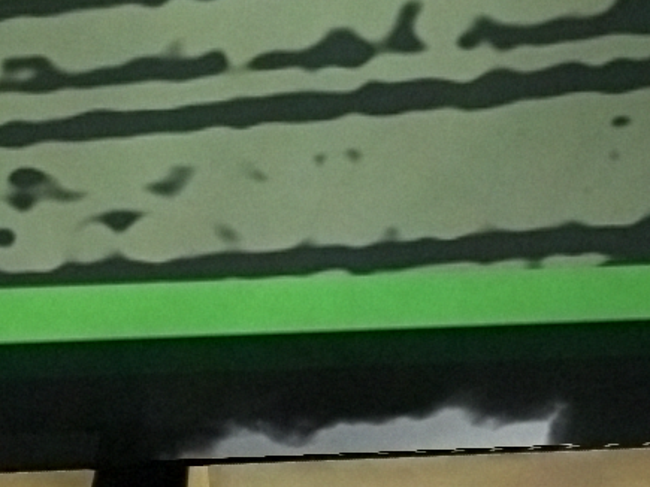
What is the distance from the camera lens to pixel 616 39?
0.120 meters

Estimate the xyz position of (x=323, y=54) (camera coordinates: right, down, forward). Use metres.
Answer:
(0.000, -0.013, 0.120)

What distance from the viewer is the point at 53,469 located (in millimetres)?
133

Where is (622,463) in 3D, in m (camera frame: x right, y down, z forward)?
(0.029, 0.021, 0.169)

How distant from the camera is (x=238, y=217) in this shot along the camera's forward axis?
4.91 inches

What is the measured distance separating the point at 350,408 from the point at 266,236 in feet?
0.050

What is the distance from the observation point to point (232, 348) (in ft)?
0.423

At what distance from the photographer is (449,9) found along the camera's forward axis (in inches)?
4.68

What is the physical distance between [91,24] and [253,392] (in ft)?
0.098

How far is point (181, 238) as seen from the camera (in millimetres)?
125

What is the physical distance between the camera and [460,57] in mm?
120

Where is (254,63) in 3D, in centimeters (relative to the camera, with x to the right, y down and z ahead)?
(-0.5, -1.2, 12.0)

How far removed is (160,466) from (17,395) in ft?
0.040

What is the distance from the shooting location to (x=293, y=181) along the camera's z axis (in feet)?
0.406

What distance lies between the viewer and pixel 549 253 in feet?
0.414
